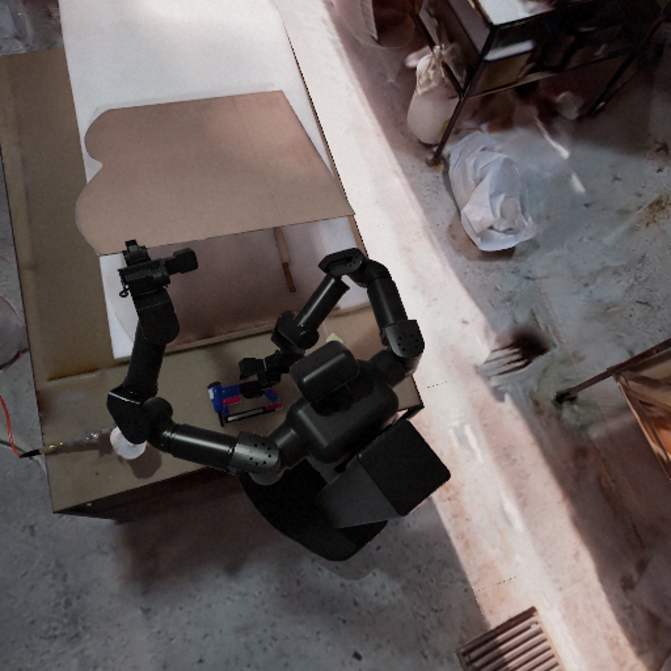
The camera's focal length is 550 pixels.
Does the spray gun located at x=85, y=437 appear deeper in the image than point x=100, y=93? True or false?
False.
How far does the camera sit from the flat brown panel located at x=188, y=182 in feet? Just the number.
5.5
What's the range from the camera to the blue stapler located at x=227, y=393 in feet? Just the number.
5.9
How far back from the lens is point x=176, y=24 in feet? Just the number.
7.5
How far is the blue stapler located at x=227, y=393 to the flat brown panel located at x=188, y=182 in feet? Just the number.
2.2
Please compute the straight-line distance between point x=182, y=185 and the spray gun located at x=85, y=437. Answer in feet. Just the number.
2.7
